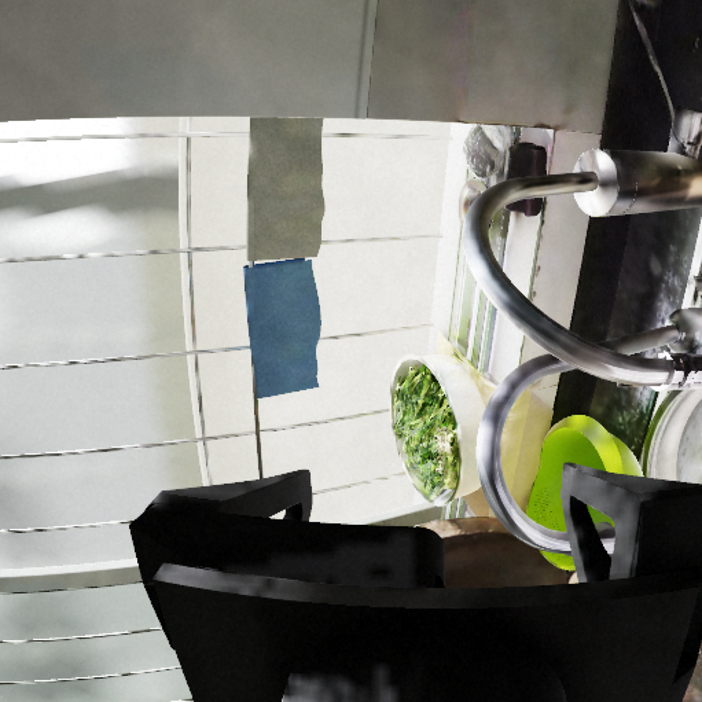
| the spot at (x=559, y=74) or the blue rag at pixel (x=278, y=287) in front | spot at (x=559, y=74) |
| camera-to-grey rag at pixel (x=291, y=161) distance (centimetres) | 59.6 |
| depth to the spot at (x=414, y=632) (centimetres) | 9.7 |
| larger camera distance the spot at (x=305, y=584) or the spot at (x=305, y=190) | spot at (x=305, y=190) |
| dist the grey rag at pixel (x=291, y=161) to the spot at (x=559, y=74) (centimetres) | 29.9 |
